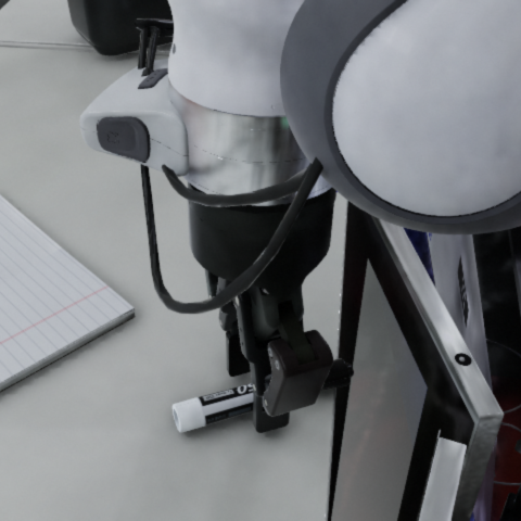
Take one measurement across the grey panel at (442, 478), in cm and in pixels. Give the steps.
Real size ≈ 2.1 cm
Opposite edges: (427, 475), (458, 482)
Apparent size = √((458 - 427)² + (482 - 475)²) = 32 px
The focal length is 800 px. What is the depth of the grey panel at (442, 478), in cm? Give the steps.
Distance from the camera = focal length × real size / apparent size = 800 × 2.1 / 32 = 52.5 cm
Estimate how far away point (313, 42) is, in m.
0.228
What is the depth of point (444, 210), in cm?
23.3
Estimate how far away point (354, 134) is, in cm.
22.7
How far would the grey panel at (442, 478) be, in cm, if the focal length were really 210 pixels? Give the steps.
Distance from the camera = focal length × real size / apparent size = 210 × 2.1 / 32 = 13.8 cm
